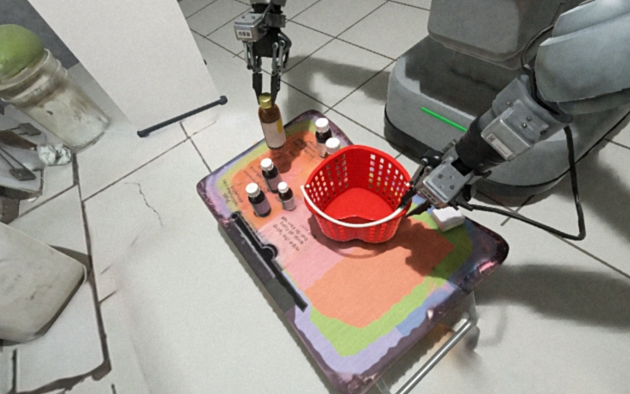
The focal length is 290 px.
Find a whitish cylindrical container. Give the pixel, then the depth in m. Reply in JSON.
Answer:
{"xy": [69, 116], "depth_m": 1.398}

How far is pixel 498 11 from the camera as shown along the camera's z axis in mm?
584

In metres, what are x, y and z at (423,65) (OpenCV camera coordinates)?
(0.317, -0.387, 0.934)

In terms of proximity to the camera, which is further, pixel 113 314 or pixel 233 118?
pixel 233 118

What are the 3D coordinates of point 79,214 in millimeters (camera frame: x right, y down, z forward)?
(-1069, 83, 1221)

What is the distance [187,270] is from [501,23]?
1.05 m

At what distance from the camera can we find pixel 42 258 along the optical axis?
88.2 centimetres

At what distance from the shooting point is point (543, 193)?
93.2 cm

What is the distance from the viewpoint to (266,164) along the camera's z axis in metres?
0.68

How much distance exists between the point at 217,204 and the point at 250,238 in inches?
6.02

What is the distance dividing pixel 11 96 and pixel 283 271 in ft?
5.09

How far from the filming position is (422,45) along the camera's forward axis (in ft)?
3.27

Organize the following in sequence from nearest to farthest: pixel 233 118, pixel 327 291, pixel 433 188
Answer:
1. pixel 433 188
2. pixel 327 291
3. pixel 233 118

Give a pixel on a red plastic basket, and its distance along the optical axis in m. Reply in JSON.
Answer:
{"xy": [339, 218], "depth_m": 0.537}

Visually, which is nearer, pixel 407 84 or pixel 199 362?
pixel 199 362

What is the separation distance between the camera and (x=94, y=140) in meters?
1.52

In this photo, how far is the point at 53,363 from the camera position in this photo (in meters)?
0.85

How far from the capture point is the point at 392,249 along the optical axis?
24.52 inches

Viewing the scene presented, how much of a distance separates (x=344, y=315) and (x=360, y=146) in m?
0.35
